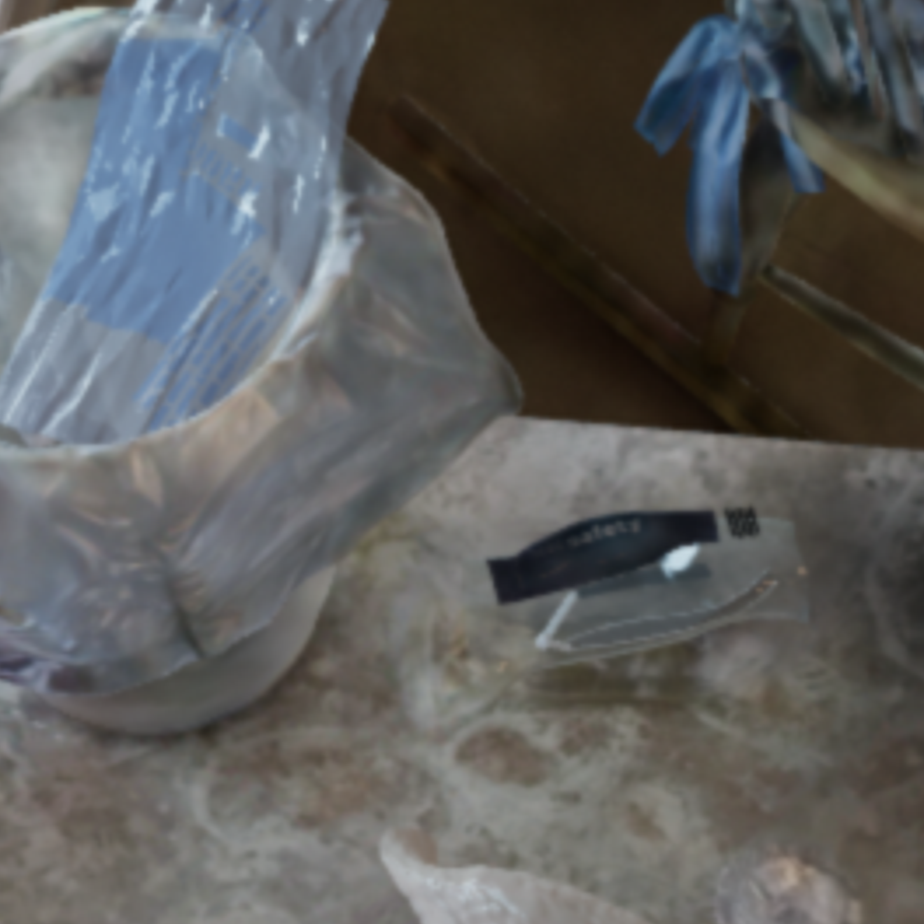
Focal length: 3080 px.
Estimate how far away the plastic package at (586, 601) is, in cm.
134.2
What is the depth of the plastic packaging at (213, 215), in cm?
123.7
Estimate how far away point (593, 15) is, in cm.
233.0
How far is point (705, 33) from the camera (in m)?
1.826
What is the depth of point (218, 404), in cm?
115.2
